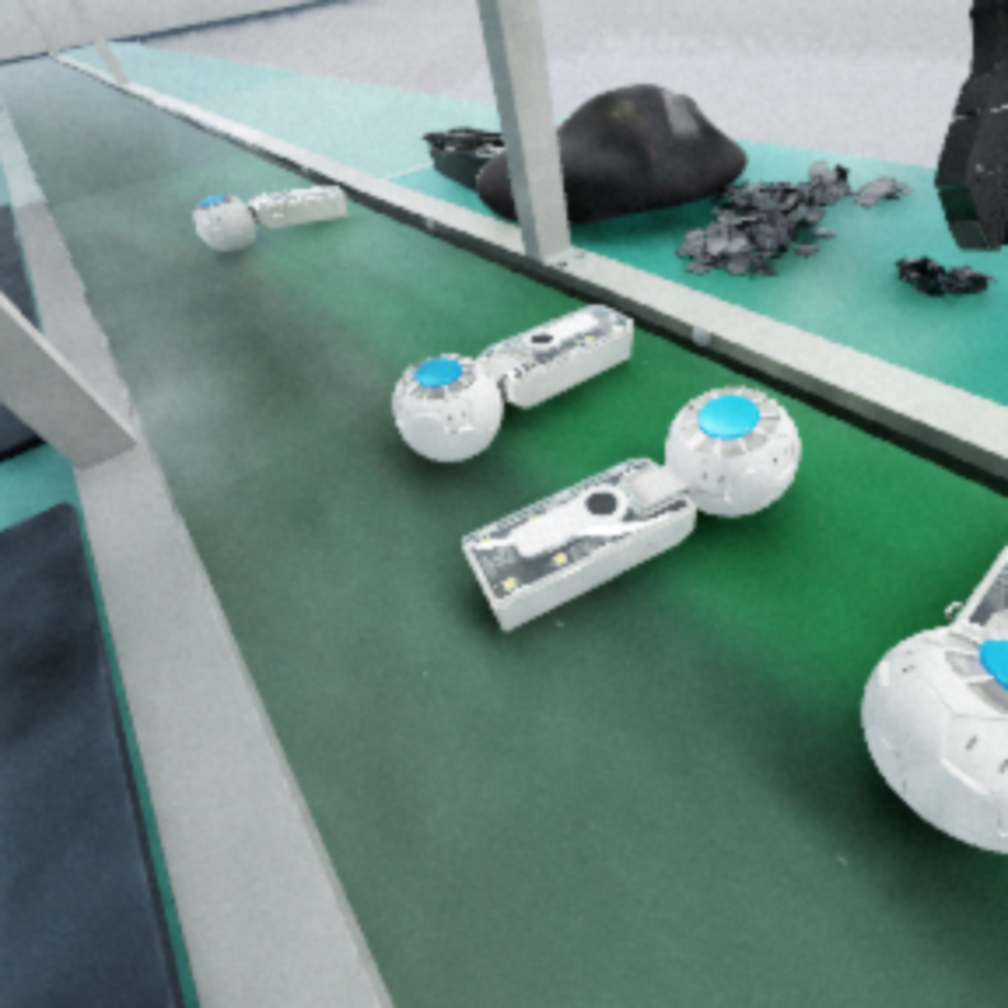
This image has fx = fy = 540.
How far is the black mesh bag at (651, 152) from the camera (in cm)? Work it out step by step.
True size ≈ 12.0 cm
Opposite edges: (639, 84), (661, 209)
Size in pixels = √((661 - 639)² + (209 - 84)²) = 127 px
Distance from the camera = focal length · true size / size in pixels = 540 · 12.0 / 127 = 51.0 cm
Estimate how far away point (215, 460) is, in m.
0.37
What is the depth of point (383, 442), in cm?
36.0
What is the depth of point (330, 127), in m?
1.04
